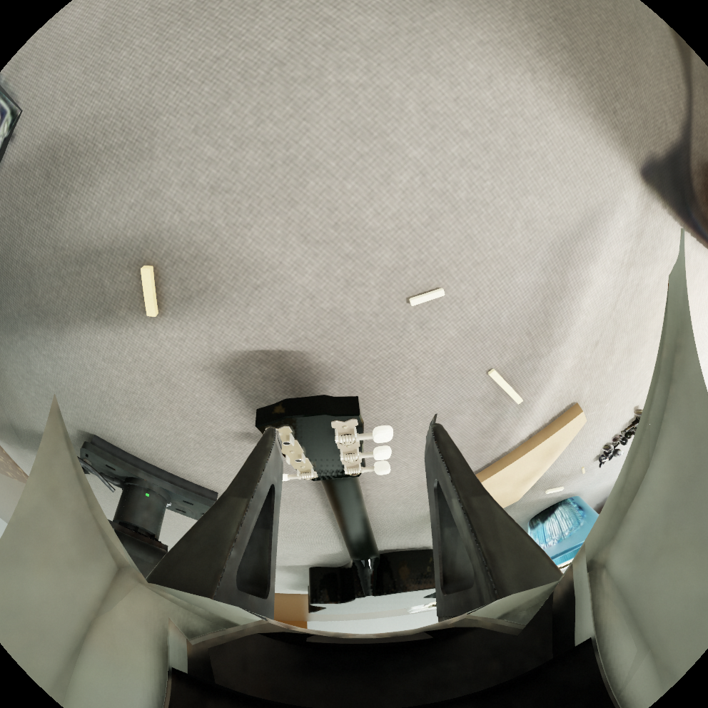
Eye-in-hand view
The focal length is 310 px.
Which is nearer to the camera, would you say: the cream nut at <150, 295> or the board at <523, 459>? The cream nut
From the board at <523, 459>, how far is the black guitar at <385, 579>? 38.1 centimetres
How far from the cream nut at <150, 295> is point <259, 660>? 22.8 centimetres
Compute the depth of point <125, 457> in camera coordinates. 30.0 centimetres
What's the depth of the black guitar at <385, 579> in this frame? 50.3 centimetres
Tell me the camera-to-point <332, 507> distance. 34.4 centimetres
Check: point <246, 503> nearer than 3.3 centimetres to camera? No
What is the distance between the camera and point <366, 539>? 42.4 centimetres
